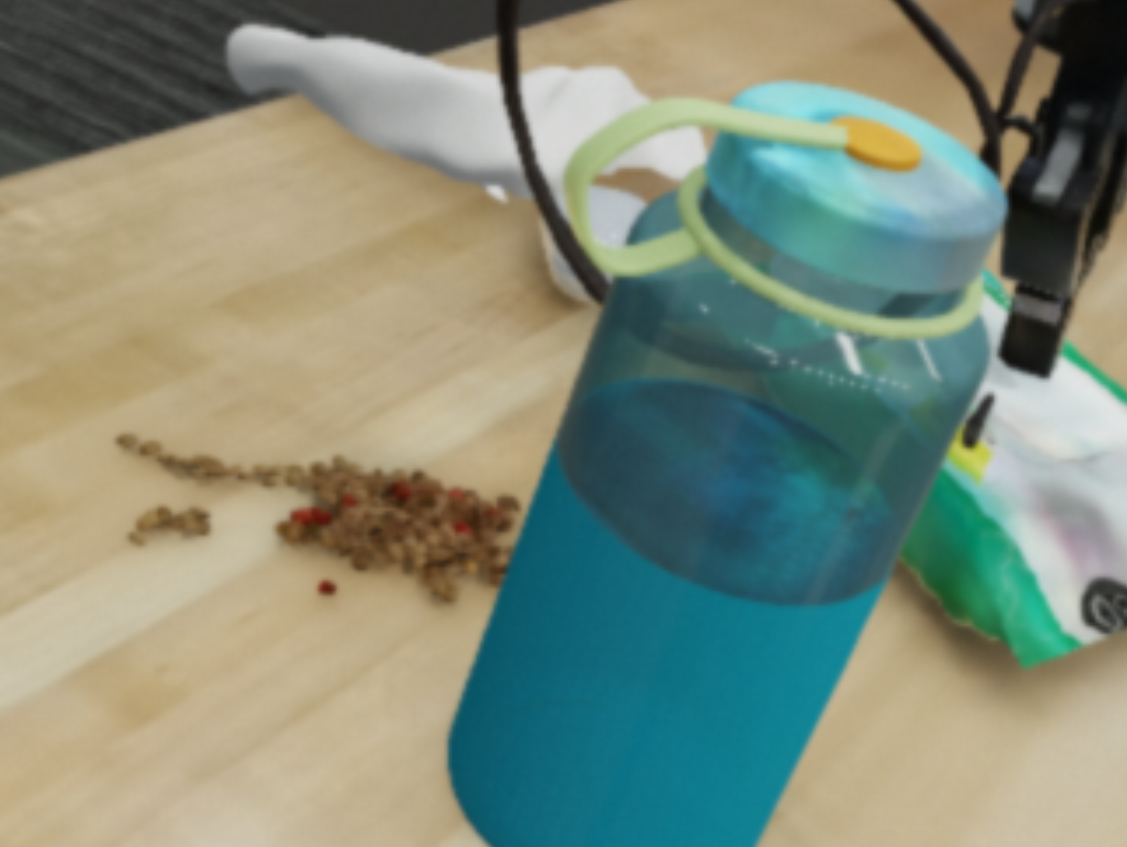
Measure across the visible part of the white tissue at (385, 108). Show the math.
Real span ≈ 4.1 cm
Endpoints: (371, 143), (409, 53)
Apparent span = √((409 - 371)² + (143 - 53)²) = 98 px
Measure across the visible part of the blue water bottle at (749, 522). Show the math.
Real span ≈ 9.0 cm
Endpoints: (539, 479), (899, 553)
Apparent span = √((899 - 539)² + (553 - 479)²) = 368 px
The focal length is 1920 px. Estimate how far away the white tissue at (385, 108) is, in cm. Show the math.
Depth = focal length × real span / apparent span = 1920 × 4.1 / 98 = 80.3 cm
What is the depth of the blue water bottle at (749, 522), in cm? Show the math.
Depth = focal length × real span / apparent span = 1920 × 9.0 / 368 = 47.0 cm
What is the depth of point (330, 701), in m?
0.537
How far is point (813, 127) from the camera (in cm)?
43.0
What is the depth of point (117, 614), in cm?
53.9
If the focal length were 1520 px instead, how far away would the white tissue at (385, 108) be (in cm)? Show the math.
Depth = focal length × real span / apparent span = 1520 × 4.1 / 98 = 63.6 cm
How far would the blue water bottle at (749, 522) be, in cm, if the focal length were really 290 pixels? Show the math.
Depth = focal length × real span / apparent span = 290 × 9.0 / 368 = 7.1 cm
